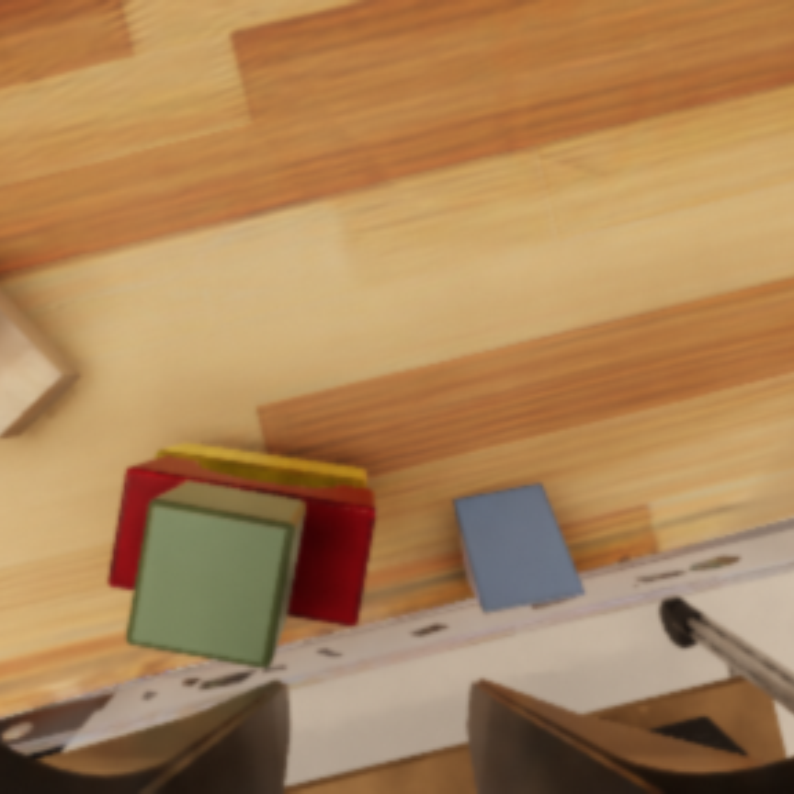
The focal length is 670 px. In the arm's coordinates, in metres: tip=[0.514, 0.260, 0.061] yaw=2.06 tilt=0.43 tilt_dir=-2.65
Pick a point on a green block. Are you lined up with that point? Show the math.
Green block: pixel (238, 580)
Going straight down, the gripper lands at: (371, 554)
Error right in the picture ≈ -0.027 m
Error up in the picture ≈ 0.015 m (measured in the arm's xy plane; from this camera angle, the point appears below the landing spot)
Picture right, in the arm's axes = (cos(yaw), sin(yaw)) = (cos(2.06), sin(2.06)) = (-0.470, 0.883)
Picture up, in the arm's axes = (-sin(yaw), cos(yaw)) = (-0.883, -0.470)
Move = error right × picture right + error up × picture up = -0.027 × (-0.470, 0.883) + 0.015 × (-0.883, -0.470) = (-0.001, -0.031) m
Goal = tip + move = (0.514, 0.260) + (-0.001, -0.031) = (0.513, 0.229) m
Length of the move = √((-0.001)² + (-0.031)²) = 0.031 m
Lined up (within 0.02 m)? 0.031 ≥ 0.02, so no
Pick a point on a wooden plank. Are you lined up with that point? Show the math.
Wooden plank: pixel (12, 351)
Going straight down, the gripper lands at: (371, 554)
Error right in the picture ≈ -0.109 m
Error up in the picture ≈ 0.065 m
Picture right, in the arm's axes = (cos(yaw), sin(yaw)) = (cos(2.06), sin(2.06)) = (-0.470, 0.883)
Picture up, in the arm's axes = (-sin(yaw), cos(yaw)) = (-0.883, -0.470)
Move = error right × picture right + error up × picture up = -0.109 × (-0.470, 0.883) + 0.065 × (-0.883, -0.470) = (-0.006, -0.127) m
Goal = tip + move = (0.514, 0.260) + (-0.006, -0.127) = (0.508, 0.133) m
Length of the move = √((-0.006)² + (-0.127)²) = 0.127 m
Lined up (within 0.02 m)? 0.127 ≥ 0.02, so no
